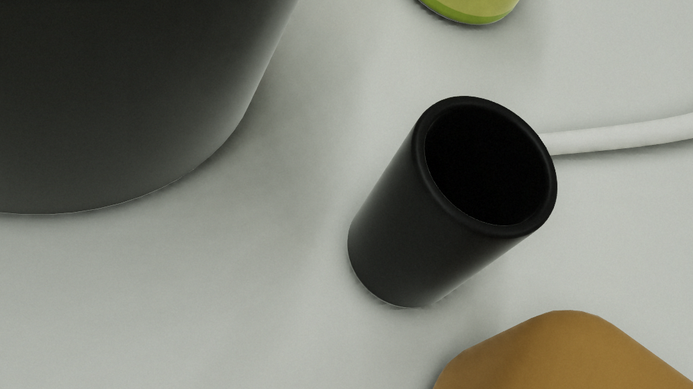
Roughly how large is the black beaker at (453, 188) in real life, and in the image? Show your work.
Physical size ~ 4.6 cm
Edge pixels: (350, 263), (534, 131)
Size in the image = sqrt((534 - 350)**2 + (263 - 131)**2) = 226 px
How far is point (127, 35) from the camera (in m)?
0.069
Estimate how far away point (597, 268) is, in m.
0.156
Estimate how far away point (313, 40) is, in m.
0.157
